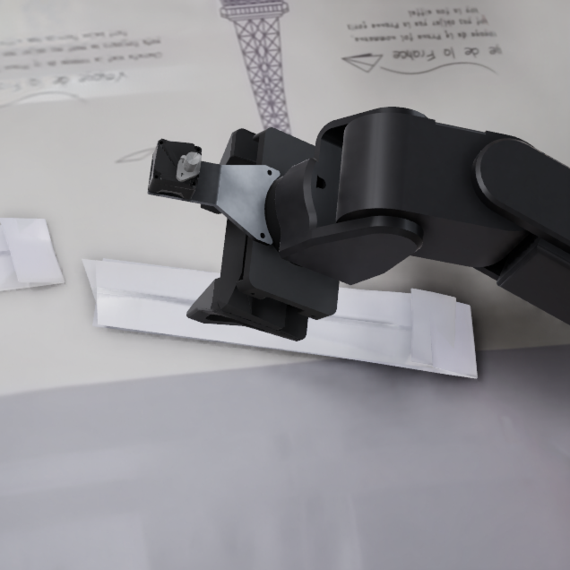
depth reading for the folded paper strip seen at <462, 350> ... 112 centimetres
the surface at <547, 272> → the folded paper strip seen at <462, 350> length ... 21 centimetres
the surface at <547, 272> camera range ... 91 centimetres
depth at the surface at <507, 275> ... 94 centimetres
